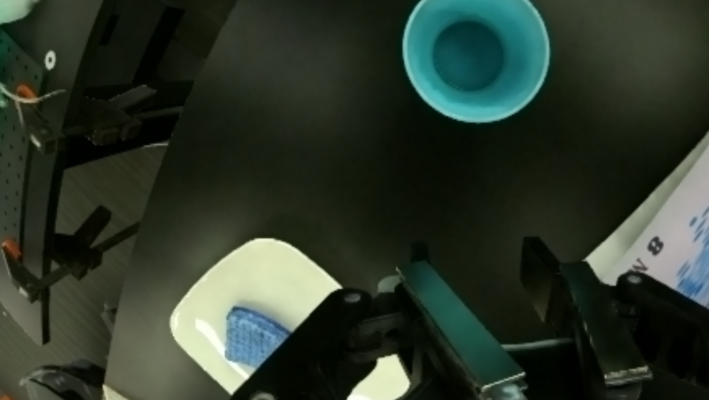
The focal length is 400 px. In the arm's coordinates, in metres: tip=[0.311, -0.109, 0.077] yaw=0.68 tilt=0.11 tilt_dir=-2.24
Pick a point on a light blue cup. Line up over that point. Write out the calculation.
Light blue cup: at (493, 30)
Where the gripper would land: (461, 178)
Offset right in the image ≈ 0.024 m
Offset up in the image ≈ 0.109 m
Image right, in the arm's axes = (cos(yaw), sin(yaw)) = (cos(0.68), sin(0.68)) = (0.778, 0.629)
Image up, in the arm's axes = (-sin(yaw), cos(yaw)) = (-0.629, 0.778)
Move = offset right · image right + offset up · image up = 0.024 · (0.778, 0.629) + 0.109 · (-0.629, 0.778) = (-0.050, 0.100) m
Goal = tip + move = (0.311, -0.109) + (-0.050, 0.100) = (0.261, -0.009) m
Distance to move = √((-0.050)² + 0.100²) = 0.112 m
Lined up before the move (within 0.02 m)? 0.112 ≥ 0.02, so no
